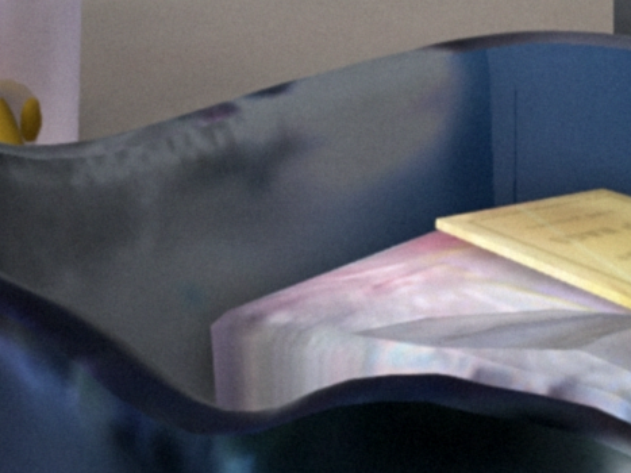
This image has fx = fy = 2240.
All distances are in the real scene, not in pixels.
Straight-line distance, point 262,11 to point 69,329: 80 cm.
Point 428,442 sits 26 cm from the camera.
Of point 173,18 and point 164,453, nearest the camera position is point 164,453.
